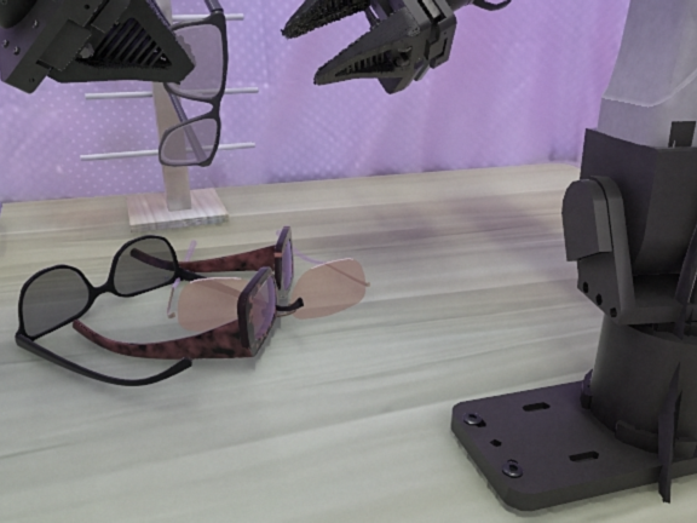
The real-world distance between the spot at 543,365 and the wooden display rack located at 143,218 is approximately 40.1cm.
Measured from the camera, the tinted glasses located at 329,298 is 45.4cm away.
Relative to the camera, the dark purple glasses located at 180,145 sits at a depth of 42.9cm.
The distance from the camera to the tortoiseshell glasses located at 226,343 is 38.8cm.
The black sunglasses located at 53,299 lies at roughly 43.6cm from the camera.
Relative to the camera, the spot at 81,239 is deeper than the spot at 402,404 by 22.8cm.
